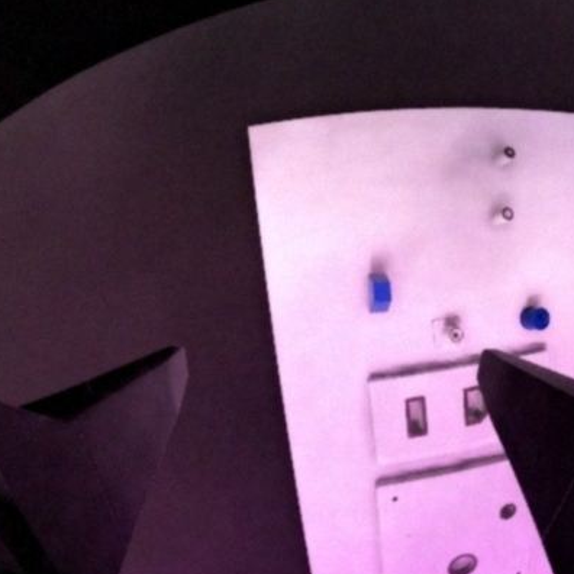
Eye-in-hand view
distance from fingertips to the small blue block at <376, 293> (m)	0.093
gripper-frame in-plane end effector move to pixel <161, 216> (m)	left 0.100; up 0.029
TCP vertical move in camera frame for pixel <260, 15>	up
TCP lateral offset to pixel <260, 15> (m)	left 0.043
